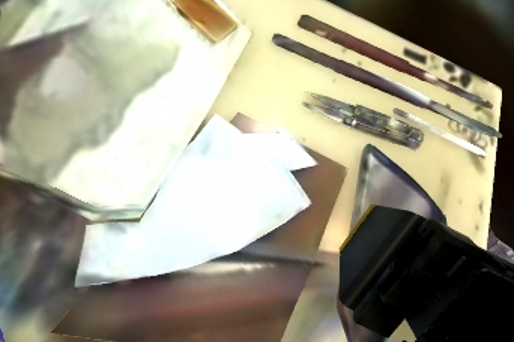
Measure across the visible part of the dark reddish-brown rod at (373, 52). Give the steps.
Real size ≈ 21.1 cm
Endpoints: (299, 19), (492, 106)
Size in the image = √((492 − 299)² + (106 − 19)²) = 212 px
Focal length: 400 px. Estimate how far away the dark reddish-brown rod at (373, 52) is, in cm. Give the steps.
Depth = focal length × real size / size in the image = 400 × 21.1 / 212 = 39.8 cm
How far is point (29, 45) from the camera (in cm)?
29.1
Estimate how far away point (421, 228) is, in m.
0.19
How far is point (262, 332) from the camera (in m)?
0.27
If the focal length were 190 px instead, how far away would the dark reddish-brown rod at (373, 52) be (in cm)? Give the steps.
Depth = focal length × real size / size in the image = 190 × 21.1 / 212 = 18.9 cm
